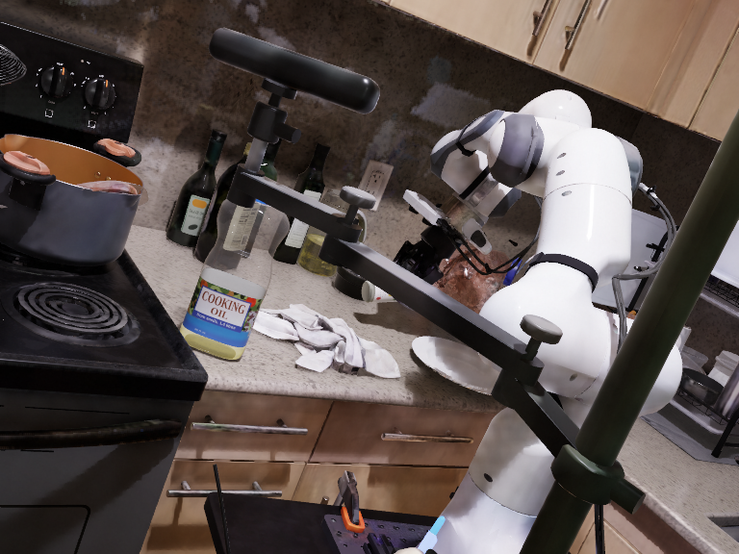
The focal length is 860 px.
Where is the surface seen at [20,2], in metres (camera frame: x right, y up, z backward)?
(-0.597, 0.470, -1.478)

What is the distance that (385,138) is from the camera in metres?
1.958

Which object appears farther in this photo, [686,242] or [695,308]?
[695,308]

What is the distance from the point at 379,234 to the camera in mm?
2068

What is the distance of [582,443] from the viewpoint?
0.570 meters

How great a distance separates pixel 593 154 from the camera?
3.482 feet

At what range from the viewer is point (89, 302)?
1206 millimetres

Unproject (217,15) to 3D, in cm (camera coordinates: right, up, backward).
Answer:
(-29.1, 50.2, -165.7)

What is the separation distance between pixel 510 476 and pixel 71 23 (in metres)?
1.109

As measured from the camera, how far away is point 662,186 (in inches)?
89.24

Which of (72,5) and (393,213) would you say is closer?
(72,5)

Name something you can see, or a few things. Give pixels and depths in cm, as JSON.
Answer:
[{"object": "oil bottle", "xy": [246, 270], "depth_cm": 127.9}]

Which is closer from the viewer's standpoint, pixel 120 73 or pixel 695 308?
pixel 120 73

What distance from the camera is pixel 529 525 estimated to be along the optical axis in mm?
1011

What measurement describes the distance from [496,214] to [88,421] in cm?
82.3

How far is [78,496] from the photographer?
3.704 feet

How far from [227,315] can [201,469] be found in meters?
0.262

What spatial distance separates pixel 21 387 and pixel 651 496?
1.032 meters
